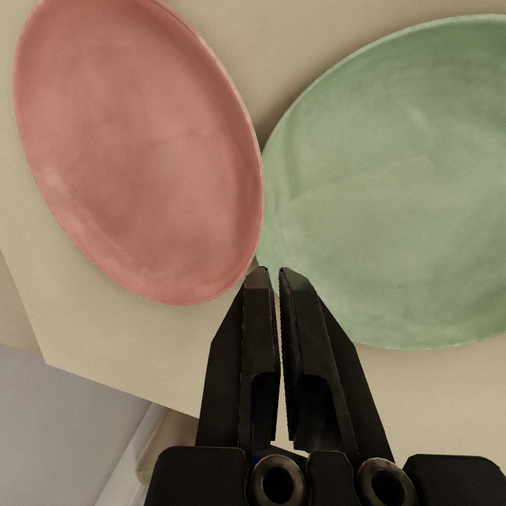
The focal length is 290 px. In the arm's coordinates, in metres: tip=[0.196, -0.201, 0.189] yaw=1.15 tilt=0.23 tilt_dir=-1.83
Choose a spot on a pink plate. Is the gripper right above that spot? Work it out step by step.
Pink plate: pixel (105, 149)
Going straight down, the gripper lands at: (303, 187)
Gap right in the picture ≈ -0.144 m
Gap up in the picture ≈ 0.013 m
Picture right, in the arm's axes = (cos(yaw), sin(yaw)) = (cos(1.15), sin(1.15)) = (0.408, 0.913)
Picture up, in the arm's axes = (-sin(yaw), cos(yaw)) = (-0.913, 0.408)
Move = gap right × picture right + gap up × picture up = -0.144 × (0.408, 0.913) + 0.013 × (-0.913, 0.408) = (-0.071, -0.126) m
New position = tip + move = (0.196, -0.201) + (-0.071, -0.126) = (0.125, -0.327) m
Length of the move = √((-0.071)² + (-0.126)²) = 0.145 m
Lined up (within 0.02 m)? 0.145 ≥ 0.02, so no
